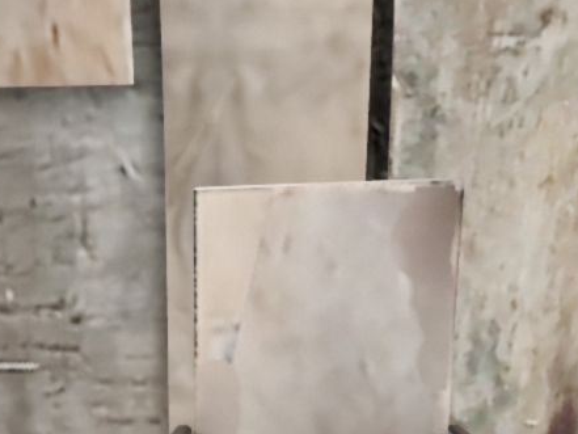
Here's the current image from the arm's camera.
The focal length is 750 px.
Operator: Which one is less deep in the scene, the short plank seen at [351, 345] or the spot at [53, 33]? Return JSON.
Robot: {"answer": "short plank seen at [351, 345]"}
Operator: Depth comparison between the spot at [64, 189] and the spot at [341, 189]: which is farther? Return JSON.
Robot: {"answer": "spot at [64, 189]"}
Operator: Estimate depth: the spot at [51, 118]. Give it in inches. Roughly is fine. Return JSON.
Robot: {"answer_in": 10}
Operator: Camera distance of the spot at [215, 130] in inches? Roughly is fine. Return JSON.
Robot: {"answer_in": 10}
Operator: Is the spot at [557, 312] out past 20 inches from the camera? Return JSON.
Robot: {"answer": false}
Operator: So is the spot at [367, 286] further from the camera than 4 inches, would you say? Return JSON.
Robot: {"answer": true}
